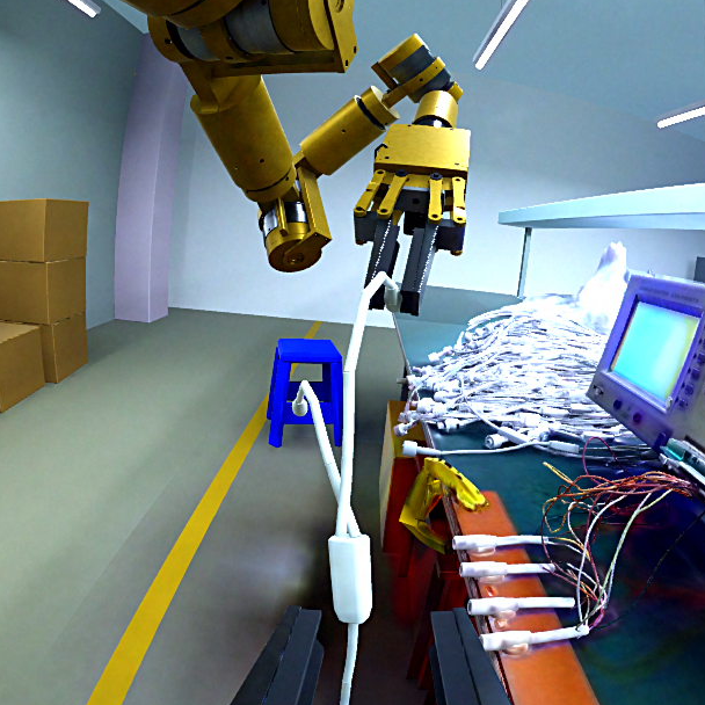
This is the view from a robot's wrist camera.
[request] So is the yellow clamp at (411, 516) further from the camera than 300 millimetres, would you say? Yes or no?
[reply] yes
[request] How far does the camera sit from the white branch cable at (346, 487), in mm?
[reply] Looks like 178 millimetres.
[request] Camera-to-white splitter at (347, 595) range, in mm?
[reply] It's about 165 millimetres away.
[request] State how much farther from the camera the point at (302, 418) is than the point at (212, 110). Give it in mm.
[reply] Just about 1660 millimetres.
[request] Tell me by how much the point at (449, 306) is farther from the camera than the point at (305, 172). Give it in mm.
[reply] About 1182 millimetres further away.
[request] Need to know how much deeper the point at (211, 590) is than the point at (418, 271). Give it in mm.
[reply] Just about 842 millimetres.
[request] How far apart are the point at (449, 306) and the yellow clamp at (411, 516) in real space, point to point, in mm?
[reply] They're about 1395 millimetres apart.
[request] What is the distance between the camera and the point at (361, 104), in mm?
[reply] Maybe 507 millimetres.
